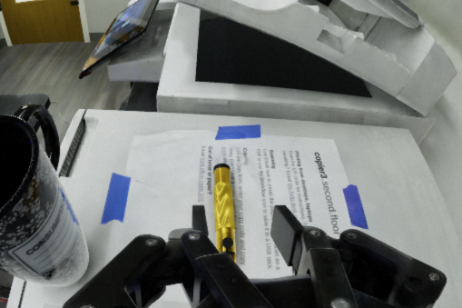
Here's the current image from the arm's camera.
the document feeder at (407, 66) L-R distance from jaws - 32.1cm to the right
remaining gripper advance to the document feeder at (407, 66) - 19.5cm
fingertip-to-spot at pixel (174, 130) lateral offset - 4.7cm to the left
planar TCP move to the spot at pixel (11, 134) - 15.4cm to the left and 5.1cm up
the yellow desoldering pump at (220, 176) separation from fingertips - 13.4cm
